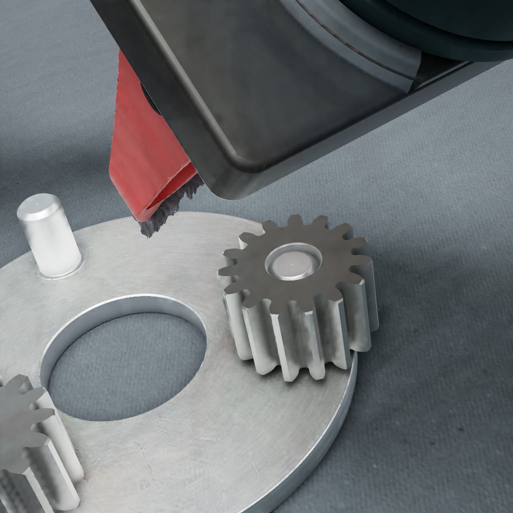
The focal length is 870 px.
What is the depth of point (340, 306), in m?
0.223
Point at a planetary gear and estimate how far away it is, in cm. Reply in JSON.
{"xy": [338, 289], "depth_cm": 22.5}
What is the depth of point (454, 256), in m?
0.280
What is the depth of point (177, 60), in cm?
11.9
